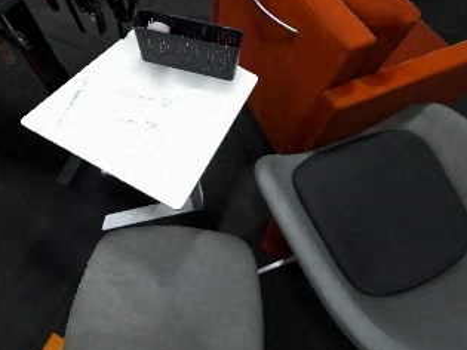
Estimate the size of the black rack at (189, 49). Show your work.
Real span ~ 25.4 cm
Opposite edges: (133, 29), (239, 53)
Span in the image = sqrt((239 - 133)**2 + (53 - 29)**2) = 109 px
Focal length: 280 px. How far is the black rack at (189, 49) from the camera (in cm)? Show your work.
Distance from the camera = focal length * real span / span in the image = 280 * 25.4 / 109 = 65.2 cm
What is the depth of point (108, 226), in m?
1.184
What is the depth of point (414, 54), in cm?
111.7
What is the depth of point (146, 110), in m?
0.665
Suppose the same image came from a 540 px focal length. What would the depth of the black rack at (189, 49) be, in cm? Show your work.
Distance from the camera = focal length * real span / span in the image = 540 * 25.4 / 109 = 125.8 cm
